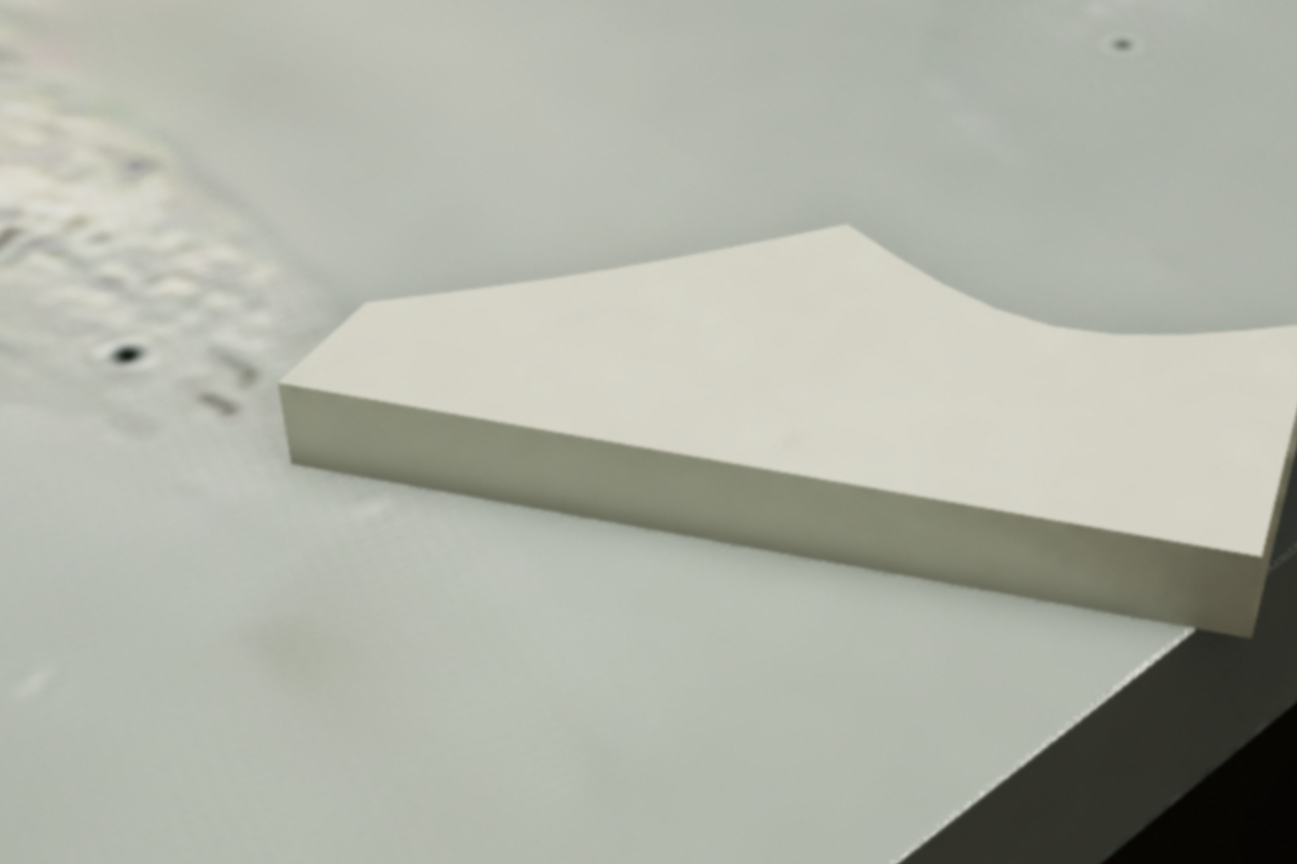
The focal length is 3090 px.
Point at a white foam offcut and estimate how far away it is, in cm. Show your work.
Location: (871, 418)
Edges: (360, 306), (1289, 475)
Span in pixels = √((1289 - 360)² + (475 - 306)²) = 944 px
True span ≈ 8.1 cm
Depth = focal length · true span / span in pixels = 3090 · 8.1 / 944 = 26.5 cm
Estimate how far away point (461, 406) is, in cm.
25.7
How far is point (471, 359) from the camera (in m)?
0.261
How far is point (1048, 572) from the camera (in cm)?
25.1
